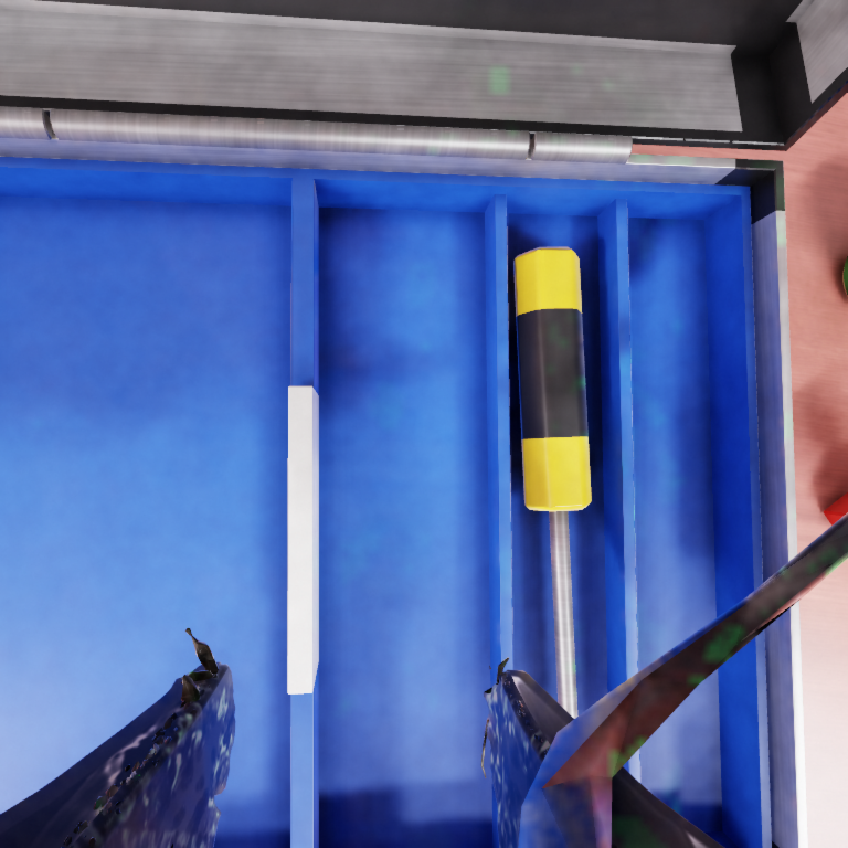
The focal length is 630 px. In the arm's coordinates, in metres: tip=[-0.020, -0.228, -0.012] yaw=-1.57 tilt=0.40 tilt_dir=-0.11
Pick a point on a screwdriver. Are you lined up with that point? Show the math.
Screwdriver: pixel (538, 272)
Spot straight below the gripper: (364, 603)
Offset right in the image: about 0.036 m
Offset up in the image: about 0.080 m
Image right, in the arm's axes = (cos(yaw), sin(yaw)) = (cos(-1.57), sin(-1.57)) = (0.001, -1.000)
Image up, in the arm's axes = (-sin(yaw), cos(yaw)) = (1.000, 0.001)
Move = offset right * image right + offset up * image up = 0.036 * (0.001, -1.000) + 0.080 * (1.000, 0.001) = (0.080, -0.036) m
New position = tip + move = (-0.020, -0.228) + (0.080, -0.036) = (0.060, -0.264) m
Length of the move = sqrt(0.080^2 + (-0.036)^2) = 0.088 m
Lined up (within 0.02 m)? 0.088 >= 0.02, so no
